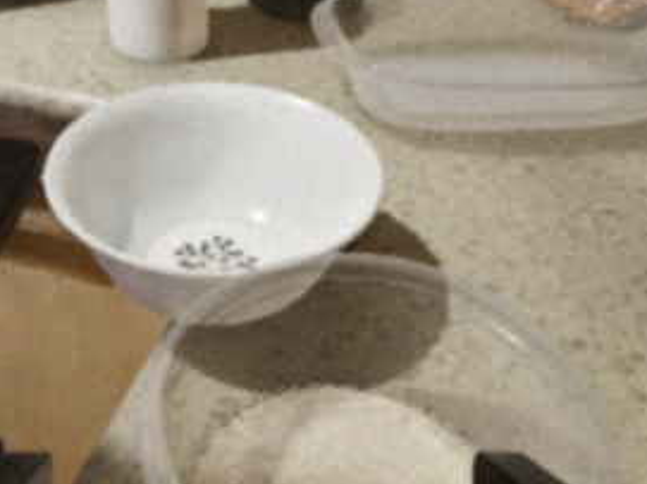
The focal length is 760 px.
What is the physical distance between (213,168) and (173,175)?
0.022 meters

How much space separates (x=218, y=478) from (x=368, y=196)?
0.435ft

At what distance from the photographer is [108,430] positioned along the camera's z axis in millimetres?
300

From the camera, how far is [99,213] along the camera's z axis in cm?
35.0

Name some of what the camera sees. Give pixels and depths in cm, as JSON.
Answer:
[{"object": "clear plastic container", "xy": [595, 48], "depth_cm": 59.9}, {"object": "clear round container", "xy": [268, 344], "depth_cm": 28.6}, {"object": "white bowl", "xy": [299, 168], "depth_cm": 38.5}]

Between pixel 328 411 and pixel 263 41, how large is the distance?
36.1 cm

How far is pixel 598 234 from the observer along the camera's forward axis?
432mm

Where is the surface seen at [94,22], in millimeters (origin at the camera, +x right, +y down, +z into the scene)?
(-183, -174, 581)

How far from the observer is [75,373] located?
0.733m

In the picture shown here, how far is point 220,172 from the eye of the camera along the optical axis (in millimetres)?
398

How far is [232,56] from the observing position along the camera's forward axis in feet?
1.829

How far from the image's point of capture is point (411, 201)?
43.8 centimetres

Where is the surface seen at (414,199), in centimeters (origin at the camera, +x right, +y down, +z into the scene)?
(4.9, -2.4, 44.0)

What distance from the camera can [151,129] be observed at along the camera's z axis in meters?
0.377
